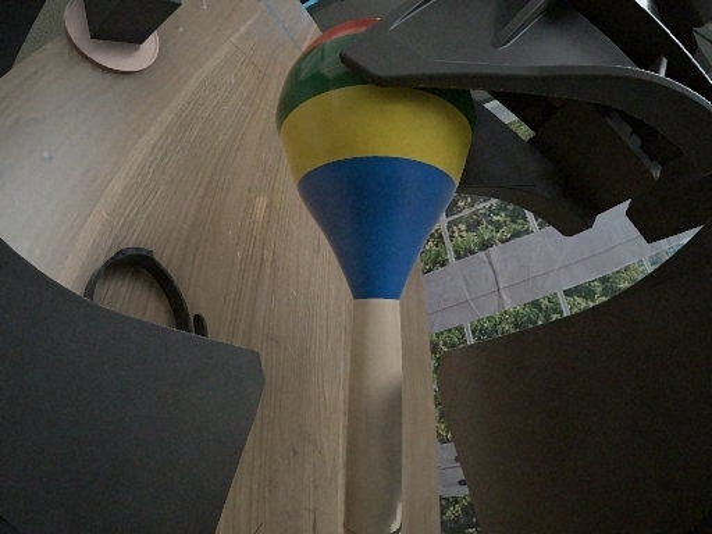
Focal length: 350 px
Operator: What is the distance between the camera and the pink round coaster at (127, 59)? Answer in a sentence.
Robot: The pink round coaster at (127, 59) appears at a camera distance of 195 mm.
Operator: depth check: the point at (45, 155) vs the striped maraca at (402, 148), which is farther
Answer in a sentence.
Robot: Of the point at (45, 155) and the striped maraca at (402, 148), the camera is farther from the point at (45, 155).
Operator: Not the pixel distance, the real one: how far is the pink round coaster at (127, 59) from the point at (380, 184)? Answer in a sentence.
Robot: distance from the pink round coaster at (127, 59) to the point at (380, 184) is roughly 256 mm
